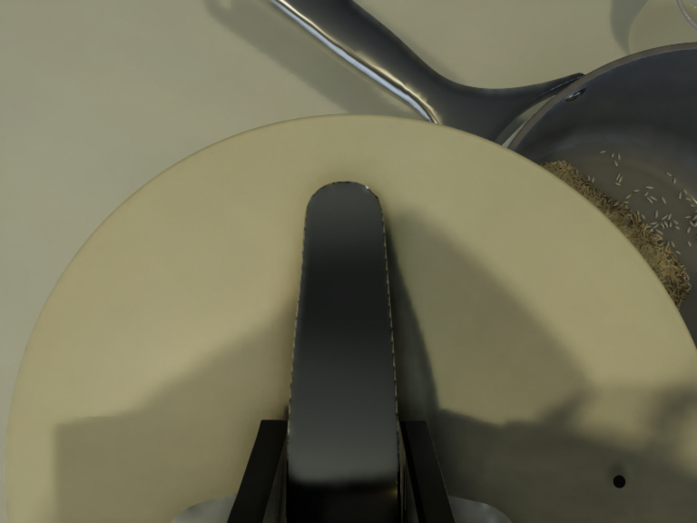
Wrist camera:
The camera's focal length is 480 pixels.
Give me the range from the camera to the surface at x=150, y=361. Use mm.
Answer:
That's 138 mm.
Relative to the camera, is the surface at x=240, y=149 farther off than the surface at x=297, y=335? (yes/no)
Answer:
yes
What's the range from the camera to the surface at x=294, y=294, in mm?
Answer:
That's 136 mm.
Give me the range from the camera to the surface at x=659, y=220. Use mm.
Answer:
Close to 307 mm.
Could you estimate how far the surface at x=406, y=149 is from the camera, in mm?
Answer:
It's roughly 138 mm from the lens.
